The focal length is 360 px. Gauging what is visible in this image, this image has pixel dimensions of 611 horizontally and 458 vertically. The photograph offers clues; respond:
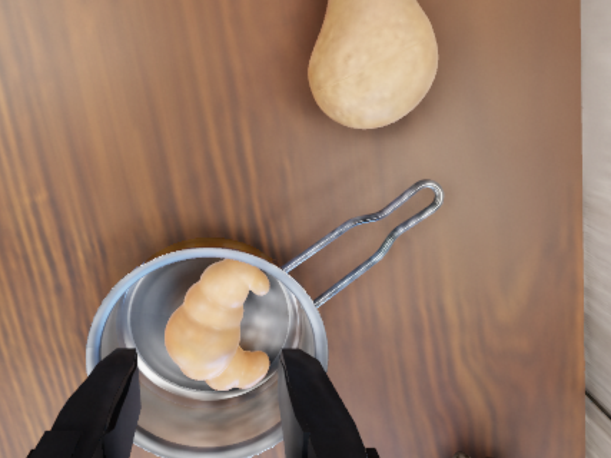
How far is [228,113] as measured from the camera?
0.151m

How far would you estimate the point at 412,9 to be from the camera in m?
0.126

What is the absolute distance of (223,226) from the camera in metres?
0.167

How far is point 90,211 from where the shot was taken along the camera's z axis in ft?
0.489

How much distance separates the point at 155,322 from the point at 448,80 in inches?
6.98

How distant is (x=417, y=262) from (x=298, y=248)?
59 mm

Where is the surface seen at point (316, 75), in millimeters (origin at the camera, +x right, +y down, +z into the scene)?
(2, -58, 131)

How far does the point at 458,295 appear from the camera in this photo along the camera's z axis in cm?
20.9

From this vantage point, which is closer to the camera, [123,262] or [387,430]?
[123,262]

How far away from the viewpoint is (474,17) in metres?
0.165

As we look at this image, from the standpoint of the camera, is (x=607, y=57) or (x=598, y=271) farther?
(x=598, y=271)

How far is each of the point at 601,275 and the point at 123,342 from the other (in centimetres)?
23.1

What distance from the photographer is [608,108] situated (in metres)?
0.181

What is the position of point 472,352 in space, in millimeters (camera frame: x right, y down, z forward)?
(78, 59, 222)

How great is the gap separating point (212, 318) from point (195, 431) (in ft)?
0.201

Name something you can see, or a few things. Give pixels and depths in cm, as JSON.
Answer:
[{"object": "croissant", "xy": [202, 329], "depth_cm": 15.2}, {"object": "brown toy chicken drumstick", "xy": [365, 43], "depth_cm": 12.1}]

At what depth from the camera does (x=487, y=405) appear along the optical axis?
0.235 meters

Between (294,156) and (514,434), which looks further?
(514,434)
